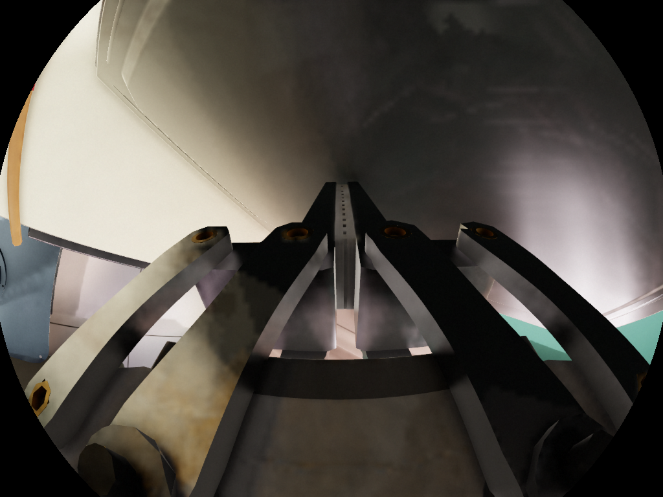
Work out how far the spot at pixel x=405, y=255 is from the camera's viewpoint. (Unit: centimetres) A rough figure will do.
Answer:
It's about 3 cm away.
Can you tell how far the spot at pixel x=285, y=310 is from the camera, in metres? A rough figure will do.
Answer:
Maybe 0.03 m.
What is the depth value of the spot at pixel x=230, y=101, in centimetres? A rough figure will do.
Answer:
Somewhere near 8 cm.
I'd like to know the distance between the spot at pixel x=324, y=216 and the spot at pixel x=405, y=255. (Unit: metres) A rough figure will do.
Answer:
roughly 0.03 m
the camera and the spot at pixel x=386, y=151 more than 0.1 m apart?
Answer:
No
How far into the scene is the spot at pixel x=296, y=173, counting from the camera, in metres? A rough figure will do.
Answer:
The spot at pixel x=296, y=173 sits about 0.12 m away.
